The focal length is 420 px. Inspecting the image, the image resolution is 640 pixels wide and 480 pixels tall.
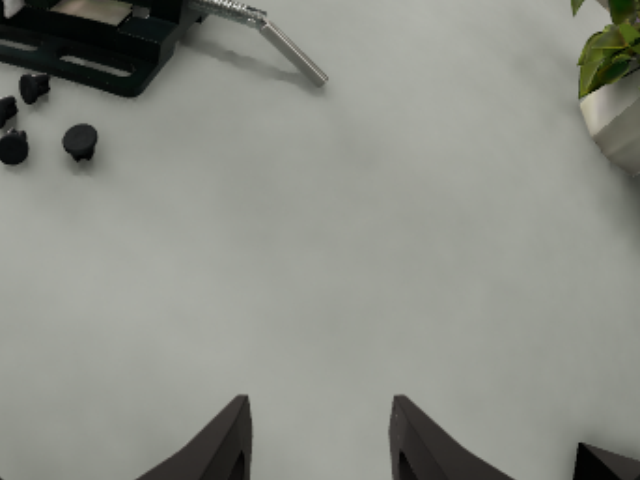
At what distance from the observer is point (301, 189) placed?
0.23 m

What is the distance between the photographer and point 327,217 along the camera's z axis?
0.23 metres

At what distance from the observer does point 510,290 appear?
250mm

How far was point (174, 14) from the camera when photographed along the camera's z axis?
0.736 feet

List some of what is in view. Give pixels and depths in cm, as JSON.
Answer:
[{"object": "black bench vise", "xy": [90, 28], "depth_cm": 21.3}, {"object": "green potted plant", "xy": [627, 77], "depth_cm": 33.4}]

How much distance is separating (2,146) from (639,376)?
1.512ft

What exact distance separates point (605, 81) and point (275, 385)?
0.40 m

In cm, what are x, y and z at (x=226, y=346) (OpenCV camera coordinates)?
(-4.2, 4.7, 18.1)

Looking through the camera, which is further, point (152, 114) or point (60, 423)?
point (152, 114)

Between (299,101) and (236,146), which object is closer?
(236,146)

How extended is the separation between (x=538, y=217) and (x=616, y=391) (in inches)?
5.78

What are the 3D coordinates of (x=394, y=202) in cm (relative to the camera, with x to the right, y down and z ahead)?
(4.4, -2.2, 24.8)

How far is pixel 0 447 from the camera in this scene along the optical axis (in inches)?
5.05

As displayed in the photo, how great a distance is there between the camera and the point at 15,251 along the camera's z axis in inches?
6.56

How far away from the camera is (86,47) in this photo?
0.722 feet

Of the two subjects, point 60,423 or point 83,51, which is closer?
point 60,423

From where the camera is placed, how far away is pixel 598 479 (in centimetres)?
18.7

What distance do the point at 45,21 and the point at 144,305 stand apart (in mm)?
200
